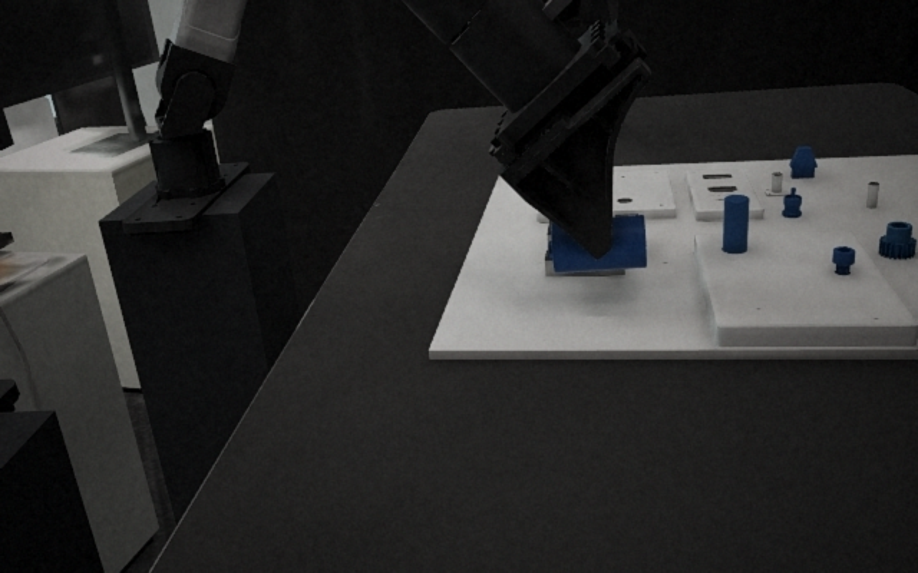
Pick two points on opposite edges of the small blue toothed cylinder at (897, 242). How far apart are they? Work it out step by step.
Physical size ≈ 2.6 cm
Endpoints: (897, 222), (897, 259)
Size in the image = 259 - 222 = 37 px
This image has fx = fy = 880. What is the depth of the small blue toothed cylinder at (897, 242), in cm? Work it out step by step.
Distance = focal length × physical size / size in the image = 880 × 2.6 / 37 = 61.8 cm
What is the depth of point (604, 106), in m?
0.500
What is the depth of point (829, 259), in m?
0.567
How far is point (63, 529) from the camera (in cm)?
51.7
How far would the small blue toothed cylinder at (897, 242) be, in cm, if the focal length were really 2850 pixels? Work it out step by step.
Distance = focal length × physical size / size in the image = 2850 × 2.6 / 37 = 200.3 cm
